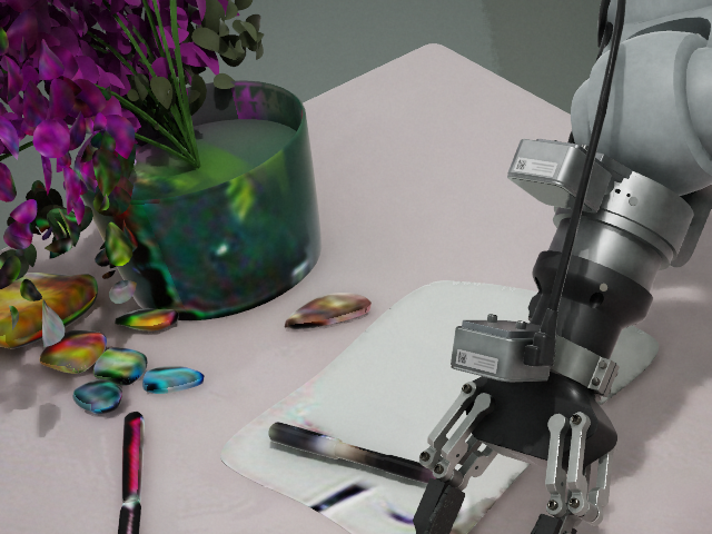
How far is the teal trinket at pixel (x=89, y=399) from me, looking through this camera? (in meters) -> 1.62
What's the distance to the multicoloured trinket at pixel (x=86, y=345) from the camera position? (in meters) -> 1.67
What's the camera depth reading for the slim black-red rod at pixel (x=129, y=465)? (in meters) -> 1.54
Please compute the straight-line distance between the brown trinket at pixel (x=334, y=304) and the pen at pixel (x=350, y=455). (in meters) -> 0.18
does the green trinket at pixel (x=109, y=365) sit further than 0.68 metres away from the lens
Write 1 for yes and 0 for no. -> 1
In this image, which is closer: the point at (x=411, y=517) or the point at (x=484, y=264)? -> point at (x=411, y=517)
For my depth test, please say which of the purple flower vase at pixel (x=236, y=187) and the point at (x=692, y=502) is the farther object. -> purple flower vase at pixel (x=236, y=187)
